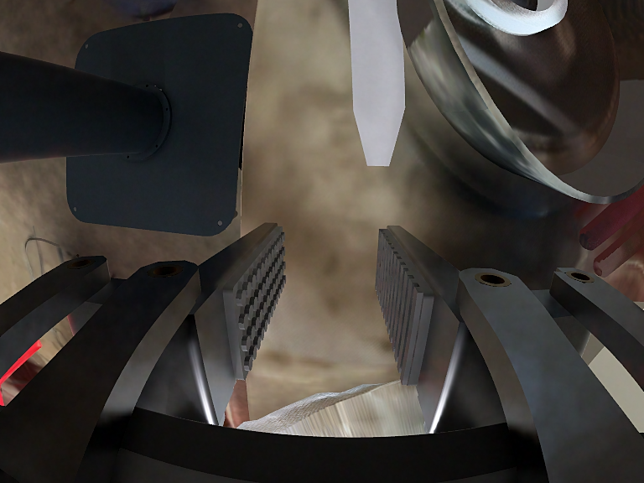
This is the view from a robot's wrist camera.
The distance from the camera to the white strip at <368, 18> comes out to 9 centimeters.
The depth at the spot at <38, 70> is 23 centimeters.
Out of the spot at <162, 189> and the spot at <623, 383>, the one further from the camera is the spot at <162, 189>.
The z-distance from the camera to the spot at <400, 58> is 10 centimeters.
